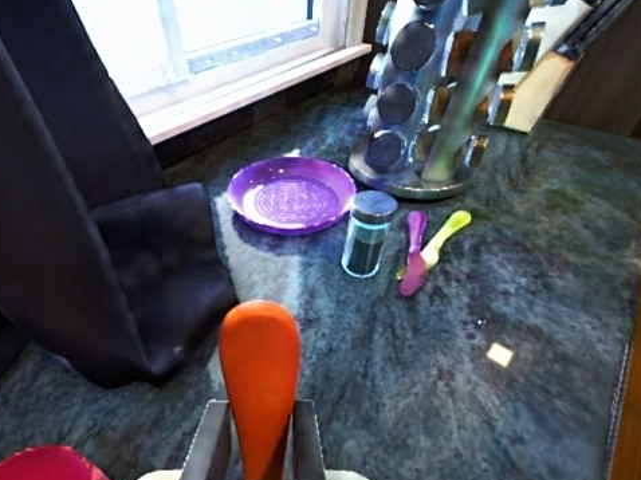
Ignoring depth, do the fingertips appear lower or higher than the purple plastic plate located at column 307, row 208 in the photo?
lower
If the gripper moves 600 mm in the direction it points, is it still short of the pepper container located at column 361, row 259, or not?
no
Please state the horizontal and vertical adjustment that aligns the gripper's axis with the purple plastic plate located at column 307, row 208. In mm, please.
47 mm right / 65 mm up
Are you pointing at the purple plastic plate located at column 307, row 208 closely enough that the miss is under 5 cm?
no
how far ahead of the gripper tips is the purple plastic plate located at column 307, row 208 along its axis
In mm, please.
~382 mm
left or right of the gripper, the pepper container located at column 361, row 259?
right
